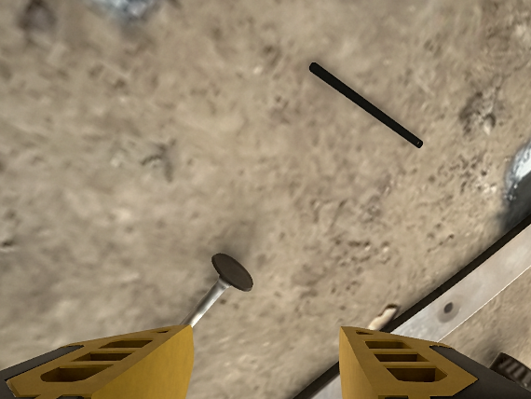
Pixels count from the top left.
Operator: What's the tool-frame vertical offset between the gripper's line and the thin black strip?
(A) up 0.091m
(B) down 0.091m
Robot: (A)
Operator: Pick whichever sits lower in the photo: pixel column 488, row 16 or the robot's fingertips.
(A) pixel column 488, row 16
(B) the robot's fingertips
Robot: (B)
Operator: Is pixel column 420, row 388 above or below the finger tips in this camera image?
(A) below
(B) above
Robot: (A)
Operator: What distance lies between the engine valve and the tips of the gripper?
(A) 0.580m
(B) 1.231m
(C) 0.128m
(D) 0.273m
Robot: (C)
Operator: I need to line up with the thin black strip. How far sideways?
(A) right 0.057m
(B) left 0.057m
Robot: (A)
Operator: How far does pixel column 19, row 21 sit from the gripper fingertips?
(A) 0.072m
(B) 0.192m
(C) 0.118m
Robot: (B)
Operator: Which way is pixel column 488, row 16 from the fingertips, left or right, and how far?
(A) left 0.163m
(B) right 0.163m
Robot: (B)
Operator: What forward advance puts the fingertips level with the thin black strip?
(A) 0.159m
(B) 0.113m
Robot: (A)
